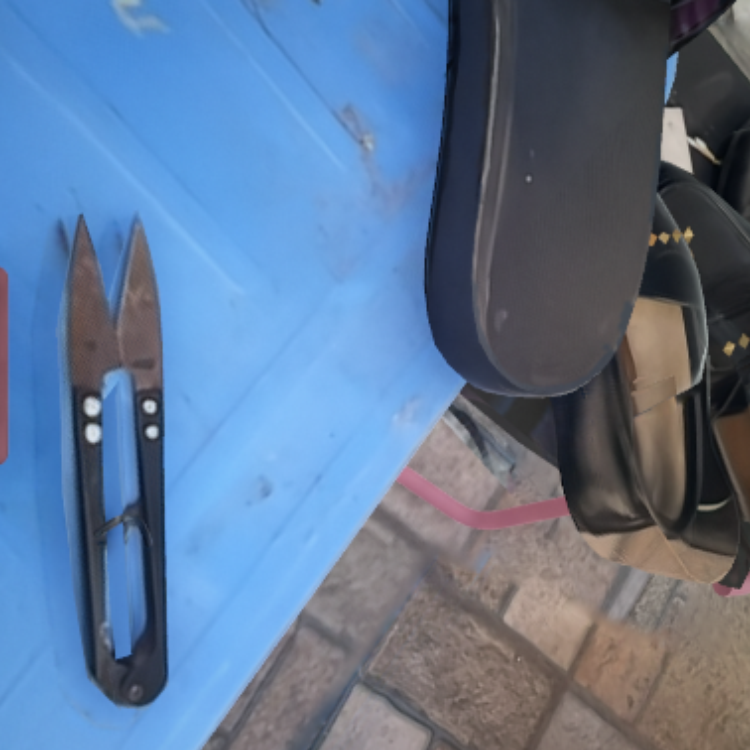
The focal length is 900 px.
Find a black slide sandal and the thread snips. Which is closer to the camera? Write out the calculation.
Black slide sandal: pixel (554, 312), depth ≈ 31.2 cm
Thread snips: pixel (96, 326), depth ≈ 25.1 cm
Depths: 25.1 < 31.2
Closer: thread snips
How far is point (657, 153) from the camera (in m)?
0.327
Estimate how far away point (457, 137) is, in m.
0.300
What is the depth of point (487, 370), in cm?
29.8
